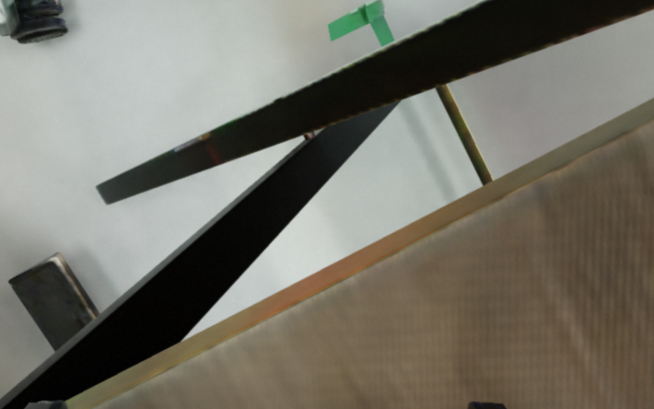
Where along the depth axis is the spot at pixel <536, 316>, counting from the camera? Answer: About 6.2 in
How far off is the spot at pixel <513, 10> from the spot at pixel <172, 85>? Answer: About 24.4 in
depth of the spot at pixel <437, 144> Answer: About 34.2 in
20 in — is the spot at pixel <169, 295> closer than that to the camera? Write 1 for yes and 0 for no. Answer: 1
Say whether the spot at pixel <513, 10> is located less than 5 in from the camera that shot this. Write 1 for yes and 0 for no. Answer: 0
